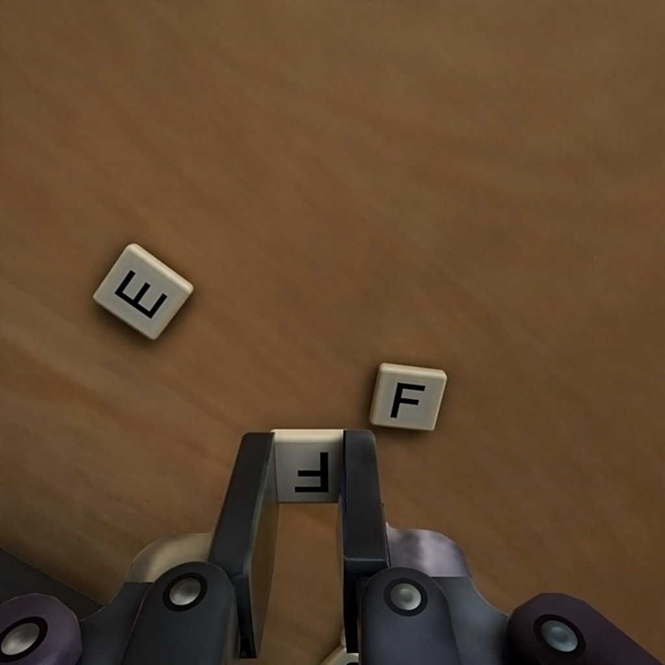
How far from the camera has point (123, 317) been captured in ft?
0.41

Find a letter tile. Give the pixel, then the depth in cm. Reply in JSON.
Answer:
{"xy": [393, 408], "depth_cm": 13.5}

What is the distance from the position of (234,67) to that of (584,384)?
12.3cm

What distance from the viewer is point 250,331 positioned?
0.430 feet

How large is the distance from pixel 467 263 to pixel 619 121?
4.6 centimetres

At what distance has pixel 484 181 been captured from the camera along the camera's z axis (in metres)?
0.12

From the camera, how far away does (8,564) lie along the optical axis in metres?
0.15

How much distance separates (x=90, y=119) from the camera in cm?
11.1

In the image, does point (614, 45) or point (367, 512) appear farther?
point (614, 45)

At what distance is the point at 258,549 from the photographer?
0.08 m

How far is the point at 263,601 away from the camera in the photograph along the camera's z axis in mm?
86

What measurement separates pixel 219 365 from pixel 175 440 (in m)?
0.03

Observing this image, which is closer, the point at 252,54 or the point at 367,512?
the point at 367,512

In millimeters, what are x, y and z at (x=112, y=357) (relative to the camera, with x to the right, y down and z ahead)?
(-61, 7, 134)

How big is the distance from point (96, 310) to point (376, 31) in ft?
0.32

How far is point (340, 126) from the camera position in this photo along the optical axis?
4.40 inches

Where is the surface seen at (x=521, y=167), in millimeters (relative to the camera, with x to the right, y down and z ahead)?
(45, -39, 115)

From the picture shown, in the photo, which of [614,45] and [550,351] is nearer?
[614,45]
